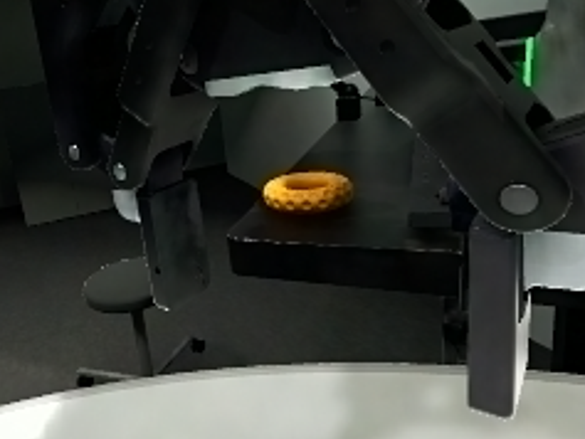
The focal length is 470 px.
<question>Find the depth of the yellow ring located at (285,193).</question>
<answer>48 centimetres.</answer>
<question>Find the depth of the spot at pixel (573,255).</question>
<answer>9 centimetres.</answer>
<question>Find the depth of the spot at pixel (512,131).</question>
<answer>8 centimetres.</answer>
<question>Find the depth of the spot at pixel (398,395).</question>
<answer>23 centimetres.</answer>
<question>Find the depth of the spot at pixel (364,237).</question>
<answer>43 centimetres.</answer>
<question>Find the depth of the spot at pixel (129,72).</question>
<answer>10 centimetres.</answer>
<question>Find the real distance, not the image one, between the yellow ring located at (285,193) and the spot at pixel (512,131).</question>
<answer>40 centimetres.</answer>
